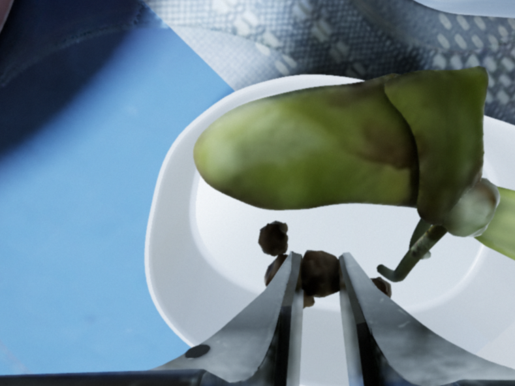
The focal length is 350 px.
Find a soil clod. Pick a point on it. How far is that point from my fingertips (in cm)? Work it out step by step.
Where the fingertips would meet: at (318, 251), depth ≈ 13.8 cm
Soil clod: at (316, 275), depth ≈ 13.2 cm
Ahead = object depth − fingertip depth = 13.2 − 13.8 = -0.6 cm
Right of the fingertips ≈ -0.1 cm
Down from the fingertips ≈ 0.8 cm
Distance = √(ahead² + right² + down²) = √((-0.6)² + (-0.1)² + 0.8²) = 1.0 cm
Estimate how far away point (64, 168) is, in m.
0.154
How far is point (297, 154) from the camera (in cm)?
10.4
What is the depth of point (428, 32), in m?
0.164
